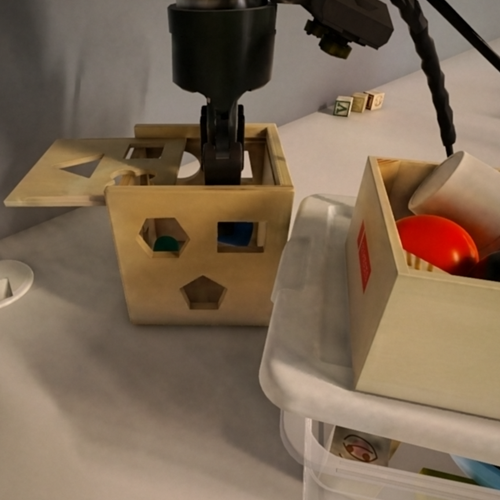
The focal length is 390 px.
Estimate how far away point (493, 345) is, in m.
0.142
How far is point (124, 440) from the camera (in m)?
0.294
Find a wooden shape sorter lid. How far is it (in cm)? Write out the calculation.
Pixel: (73, 152)
Edge pixels: (28, 172), (178, 170)
Size in pixels = √((178 - 28)² + (172 - 170)²) = 150 px
Physical size ≈ 13.3 cm
Depth = focal length × physical size / size in pixels = 390 × 13.3 / 150 = 34.6 cm
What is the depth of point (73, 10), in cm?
42.5
